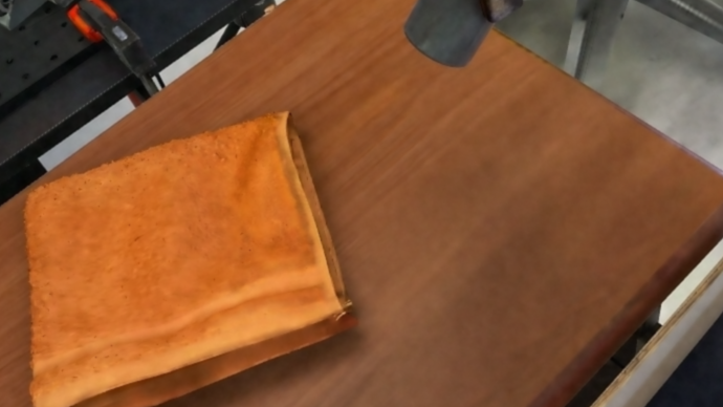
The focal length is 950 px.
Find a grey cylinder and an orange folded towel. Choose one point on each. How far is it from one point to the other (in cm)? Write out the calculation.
Grey cylinder: pixel (450, 3), depth ≈ 50.3 cm
Orange folded towel: pixel (121, 268), depth ≈ 54.9 cm
Gap across the image ≈ 23.8 cm
Depth gap = 54.9 − 50.3 = 4.6 cm
Total distance = √(gap across the image² + depth gap²) = √(23.8² + 4.6²) = 24.2 cm
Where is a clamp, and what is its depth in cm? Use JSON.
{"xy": [99, 20], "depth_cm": 70.9}
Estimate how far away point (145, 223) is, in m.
0.559
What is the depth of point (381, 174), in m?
0.593
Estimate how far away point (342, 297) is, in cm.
54.0
